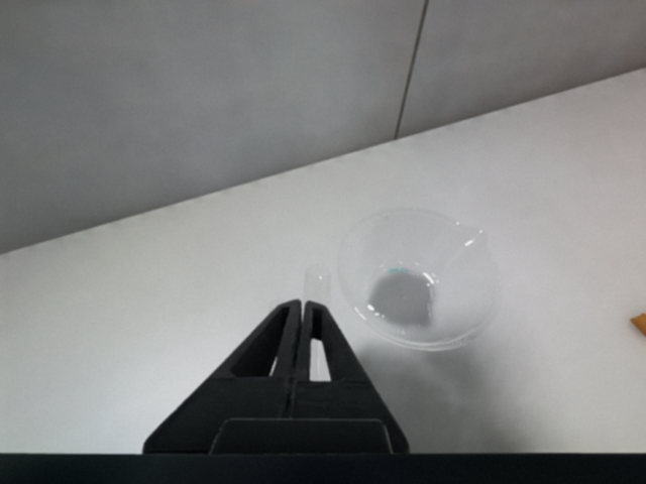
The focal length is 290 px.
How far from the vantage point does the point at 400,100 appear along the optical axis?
263mm

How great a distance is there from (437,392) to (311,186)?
0.177 m

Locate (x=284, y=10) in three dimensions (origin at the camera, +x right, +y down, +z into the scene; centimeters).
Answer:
(-2.3, -13.9, 17.3)

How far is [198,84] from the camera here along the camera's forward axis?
0.603 feet

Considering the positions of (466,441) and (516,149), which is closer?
(466,441)

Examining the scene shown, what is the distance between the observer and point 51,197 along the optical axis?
199 millimetres

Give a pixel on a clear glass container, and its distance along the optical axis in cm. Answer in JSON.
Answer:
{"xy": [401, 289], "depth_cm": 19.1}

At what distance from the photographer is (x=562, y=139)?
0.926 feet

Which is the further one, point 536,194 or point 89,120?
point 536,194

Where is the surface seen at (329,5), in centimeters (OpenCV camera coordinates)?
(0.4, -14.9, 18.1)

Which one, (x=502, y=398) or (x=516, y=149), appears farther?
(x=516, y=149)

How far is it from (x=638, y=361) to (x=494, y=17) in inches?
10.47

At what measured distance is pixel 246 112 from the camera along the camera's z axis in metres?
0.211

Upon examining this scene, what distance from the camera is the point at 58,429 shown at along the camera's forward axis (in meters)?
0.152

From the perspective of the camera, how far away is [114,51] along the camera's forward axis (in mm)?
155

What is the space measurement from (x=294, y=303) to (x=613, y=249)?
0.249m

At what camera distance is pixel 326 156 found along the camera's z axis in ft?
0.912

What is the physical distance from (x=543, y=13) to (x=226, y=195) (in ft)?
1.042
